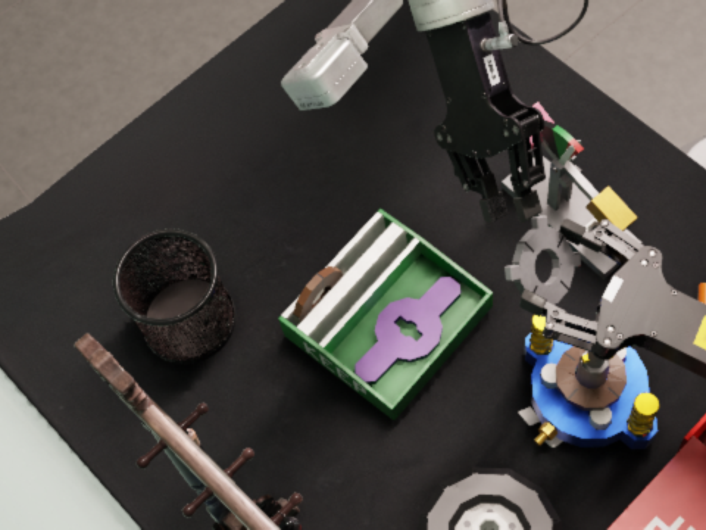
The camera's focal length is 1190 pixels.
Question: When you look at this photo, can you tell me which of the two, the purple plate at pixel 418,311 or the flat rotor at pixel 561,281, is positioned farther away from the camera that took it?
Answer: Of the purple plate at pixel 418,311 and the flat rotor at pixel 561,281, the more remote from the camera is the purple plate.

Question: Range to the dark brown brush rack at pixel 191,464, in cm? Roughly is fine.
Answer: Measured from the camera, the dark brown brush rack at pixel 191,464 is 68 centimetres away.

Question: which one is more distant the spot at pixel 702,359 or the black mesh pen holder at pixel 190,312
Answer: For the spot at pixel 702,359 versus the black mesh pen holder at pixel 190,312, the deeper object is the black mesh pen holder at pixel 190,312.

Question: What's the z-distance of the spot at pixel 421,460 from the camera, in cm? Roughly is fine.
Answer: From where the picture was taken, the spot at pixel 421,460 is about 102 centimetres away.

